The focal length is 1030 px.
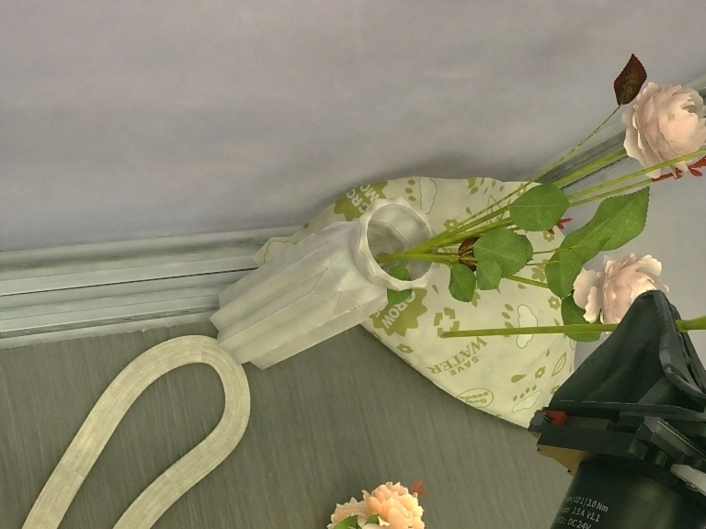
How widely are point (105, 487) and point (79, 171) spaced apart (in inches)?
10.07

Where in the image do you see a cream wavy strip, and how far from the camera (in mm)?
(55, 494), 788 mm

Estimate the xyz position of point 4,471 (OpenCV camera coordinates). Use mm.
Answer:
(-264, 157, 777)

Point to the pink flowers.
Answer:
[568,330]

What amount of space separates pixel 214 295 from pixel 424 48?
1.163ft

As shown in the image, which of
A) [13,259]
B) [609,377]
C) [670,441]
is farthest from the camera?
[13,259]

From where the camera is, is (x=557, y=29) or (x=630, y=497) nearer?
(x=630, y=497)

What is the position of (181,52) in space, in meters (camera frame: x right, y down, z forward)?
(-0.098, -0.121, 0.588)

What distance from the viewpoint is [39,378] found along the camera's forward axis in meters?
0.81

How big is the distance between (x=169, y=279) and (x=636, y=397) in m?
0.54

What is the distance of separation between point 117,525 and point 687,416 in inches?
21.01

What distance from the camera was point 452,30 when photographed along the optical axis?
661mm

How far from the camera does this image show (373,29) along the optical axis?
0.63 metres

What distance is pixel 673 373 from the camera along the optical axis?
43.1cm

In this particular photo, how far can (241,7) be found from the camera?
553mm

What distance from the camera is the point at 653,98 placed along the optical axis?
2.054ft

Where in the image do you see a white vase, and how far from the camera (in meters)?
[328,282], 0.761 meters

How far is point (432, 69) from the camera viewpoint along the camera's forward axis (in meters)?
0.72

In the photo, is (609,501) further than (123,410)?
No

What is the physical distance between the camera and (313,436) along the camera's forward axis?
0.93 meters
